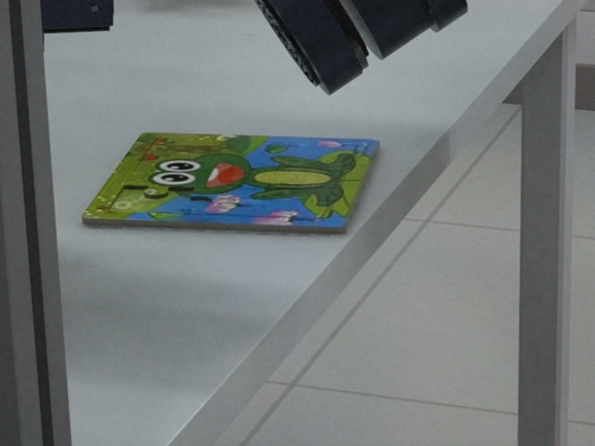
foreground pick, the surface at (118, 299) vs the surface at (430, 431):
The surface at (118, 299).
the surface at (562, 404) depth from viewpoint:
195 cm.
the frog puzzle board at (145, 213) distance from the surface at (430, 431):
143 cm.
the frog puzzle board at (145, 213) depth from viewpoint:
119 cm.
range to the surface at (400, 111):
136 cm.
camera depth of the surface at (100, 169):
127 cm.
